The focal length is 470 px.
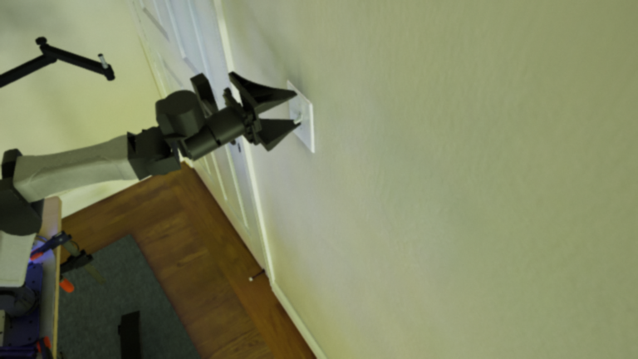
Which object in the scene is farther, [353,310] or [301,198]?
[353,310]

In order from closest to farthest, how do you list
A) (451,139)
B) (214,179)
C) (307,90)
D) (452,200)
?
(451,139) < (452,200) < (307,90) < (214,179)

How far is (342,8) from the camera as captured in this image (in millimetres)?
593

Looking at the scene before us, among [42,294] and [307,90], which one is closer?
[307,90]

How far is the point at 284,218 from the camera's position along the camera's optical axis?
1.342 metres

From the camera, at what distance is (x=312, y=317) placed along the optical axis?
164.6 centimetres

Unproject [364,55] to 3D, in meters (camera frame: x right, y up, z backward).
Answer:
(0.058, 0.160, -0.601)

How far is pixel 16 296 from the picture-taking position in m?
0.969

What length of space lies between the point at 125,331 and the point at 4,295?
99.9cm

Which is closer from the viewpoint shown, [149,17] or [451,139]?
[451,139]

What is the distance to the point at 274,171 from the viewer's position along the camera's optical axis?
120.1 centimetres

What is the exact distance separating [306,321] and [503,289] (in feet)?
4.191

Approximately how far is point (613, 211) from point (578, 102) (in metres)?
0.099

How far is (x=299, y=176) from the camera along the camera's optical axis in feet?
3.425

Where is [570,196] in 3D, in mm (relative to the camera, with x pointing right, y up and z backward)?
(228, -15, -425)

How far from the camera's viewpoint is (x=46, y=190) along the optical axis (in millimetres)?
772

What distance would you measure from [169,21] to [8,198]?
840mm

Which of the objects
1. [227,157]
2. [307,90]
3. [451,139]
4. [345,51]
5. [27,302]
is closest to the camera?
[451,139]

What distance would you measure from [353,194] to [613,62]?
533 mm

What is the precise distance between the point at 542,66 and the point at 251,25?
0.612 meters

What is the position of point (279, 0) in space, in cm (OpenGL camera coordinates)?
(-6.1, 27.9, -72.8)

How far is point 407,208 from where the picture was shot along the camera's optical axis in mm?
694

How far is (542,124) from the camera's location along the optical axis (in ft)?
1.357
